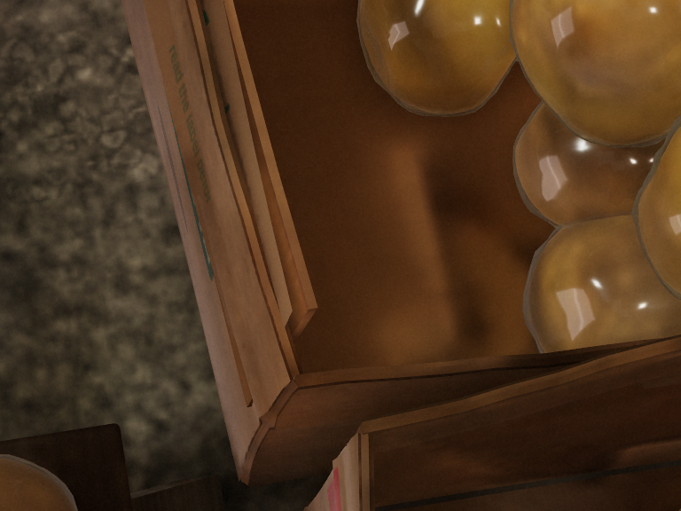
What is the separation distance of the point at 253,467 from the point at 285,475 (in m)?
0.048

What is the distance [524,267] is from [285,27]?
0.539 feet

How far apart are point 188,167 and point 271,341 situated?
10.7cm

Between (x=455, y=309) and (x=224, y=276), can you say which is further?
(x=455, y=309)

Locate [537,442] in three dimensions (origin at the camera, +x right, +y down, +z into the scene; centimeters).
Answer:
(8.7, 8.2, 137.4)

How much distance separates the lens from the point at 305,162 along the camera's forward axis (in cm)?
149.8

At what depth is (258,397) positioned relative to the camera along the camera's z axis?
1.304 meters

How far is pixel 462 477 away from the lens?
143.6cm

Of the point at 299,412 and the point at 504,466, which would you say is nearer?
the point at 299,412

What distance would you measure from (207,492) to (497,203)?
278 mm

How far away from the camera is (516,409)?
1.268m

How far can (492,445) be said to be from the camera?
135.2cm

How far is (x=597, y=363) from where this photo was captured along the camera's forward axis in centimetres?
124.0

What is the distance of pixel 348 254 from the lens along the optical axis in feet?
4.892

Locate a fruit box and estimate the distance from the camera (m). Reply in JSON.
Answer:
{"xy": [536, 430], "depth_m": 1.340}

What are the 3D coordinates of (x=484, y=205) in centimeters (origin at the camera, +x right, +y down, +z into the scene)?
(6.9, -2.4, 149.4)

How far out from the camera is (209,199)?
1.312 metres
